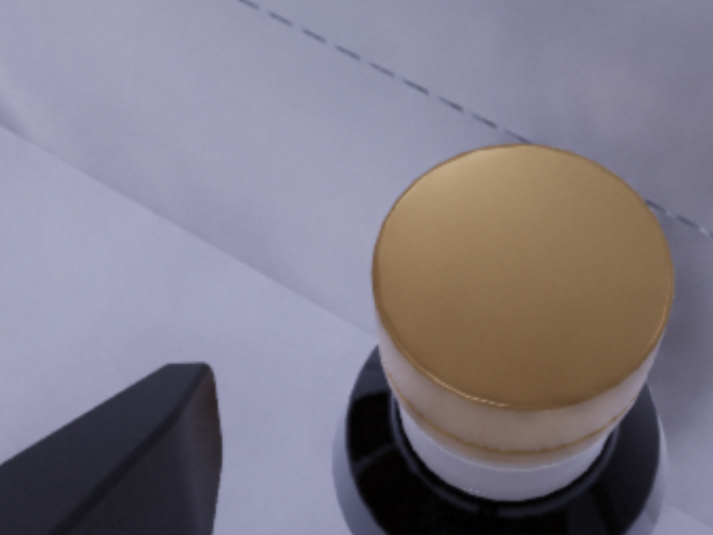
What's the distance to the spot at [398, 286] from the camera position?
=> 14.1 cm.
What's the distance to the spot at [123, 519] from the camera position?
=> 8.1 cm.
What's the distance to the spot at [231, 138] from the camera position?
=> 31.9 cm.
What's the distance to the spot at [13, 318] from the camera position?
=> 40.9 cm.
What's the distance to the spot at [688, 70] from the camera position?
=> 18.2 cm.
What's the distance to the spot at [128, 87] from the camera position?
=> 33.3 cm.
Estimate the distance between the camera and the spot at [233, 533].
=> 37.0 cm.
